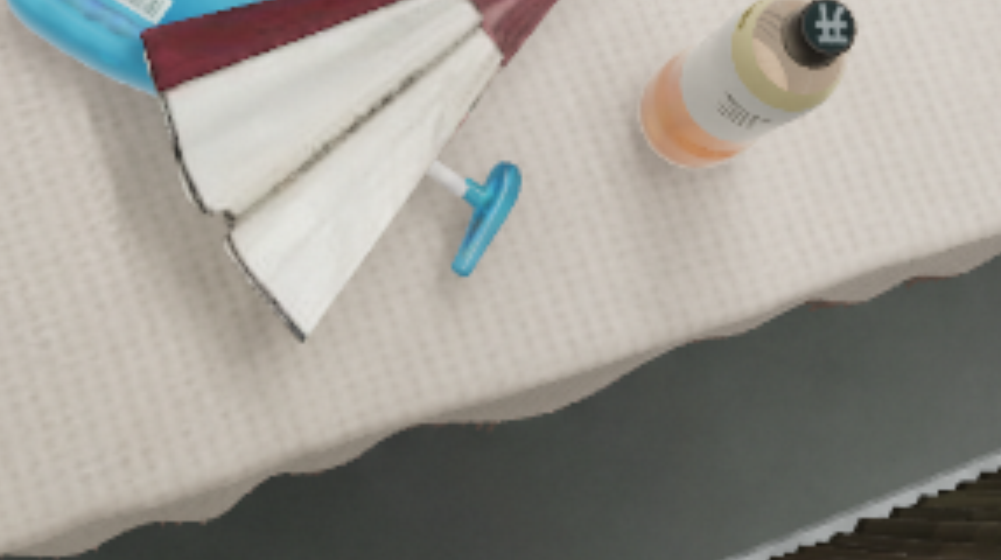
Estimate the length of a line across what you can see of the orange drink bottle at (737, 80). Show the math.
Real size ≈ 5.8 cm
Edge pixels: (707, 35), (770, 128)
Size in pixels = sqrt((770 - 707)^2 + (128 - 35)^2) = 112 px
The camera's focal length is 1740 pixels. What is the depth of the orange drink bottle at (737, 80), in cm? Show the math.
Depth = focal length * real size / size in pixels = 1740 * 5.8 / 112 = 90.1 cm
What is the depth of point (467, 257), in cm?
94.6
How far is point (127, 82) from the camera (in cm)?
93.7
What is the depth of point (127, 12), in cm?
91.0
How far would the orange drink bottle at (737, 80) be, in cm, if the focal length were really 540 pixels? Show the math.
Depth = focal length * real size / size in pixels = 540 * 5.8 / 112 = 28.0 cm
